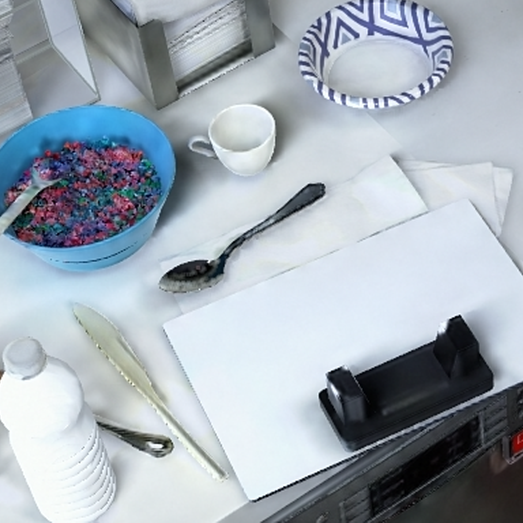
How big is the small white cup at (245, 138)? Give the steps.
True span ≈ 6.5 cm
Opposite edges: (211, 120), (272, 152)
Span in the image = √((272 - 211)² + (152 - 120)²) = 69 px
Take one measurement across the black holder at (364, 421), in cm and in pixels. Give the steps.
True span ≈ 13.5 cm
Opposite edges: (327, 418), (479, 350)
Span in the image = √((479 - 327)² + (418 - 350)²) = 167 px
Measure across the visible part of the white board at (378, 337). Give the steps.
True span ≈ 30.0 cm
Opposite edges: (205, 414), (522, 275)
Span in the image = √((522 - 205)² + (414 - 275)²) = 346 px
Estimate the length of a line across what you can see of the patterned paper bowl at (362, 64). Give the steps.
True span ≈ 15.0 cm
Opposite edges: (298, 55), (453, 55)
Span in the image = 453 - 298 = 155 px
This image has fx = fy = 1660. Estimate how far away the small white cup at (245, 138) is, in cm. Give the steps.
Depth = focal length · true span / span in the image = 1660 · 6.5 / 69 = 156.4 cm
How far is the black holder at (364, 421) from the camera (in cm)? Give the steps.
Depth = focal length · true span / span in the image = 1660 · 13.5 / 167 = 134.2 cm
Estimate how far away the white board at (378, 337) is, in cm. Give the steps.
Depth = focal length · true span / span in the image = 1660 · 30.0 / 346 = 143.9 cm
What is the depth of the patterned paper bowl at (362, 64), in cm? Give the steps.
Depth = focal length · true span / span in the image = 1660 · 15.0 / 155 = 160.6 cm
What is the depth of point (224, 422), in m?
1.37
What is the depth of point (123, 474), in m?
1.36
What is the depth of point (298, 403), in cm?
137.9
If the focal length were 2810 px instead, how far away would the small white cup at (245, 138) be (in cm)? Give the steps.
Depth = focal length · true span / span in the image = 2810 · 6.5 / 69 = 264.7 cm
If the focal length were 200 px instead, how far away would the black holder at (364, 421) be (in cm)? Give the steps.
Depth = focal length · true span / span in the image = 200 · 13.5 / 167 = 16.2 cm
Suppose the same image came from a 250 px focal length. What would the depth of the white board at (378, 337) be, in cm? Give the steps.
Depth = focal length · true span / span in the image = 250 · 30.0 / 346 = 21.7 cm
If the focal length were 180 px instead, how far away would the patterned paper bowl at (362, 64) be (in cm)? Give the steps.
Depth = focal length · true span / span in the image = 180 · 15.0 / 155 = 17.4 cm
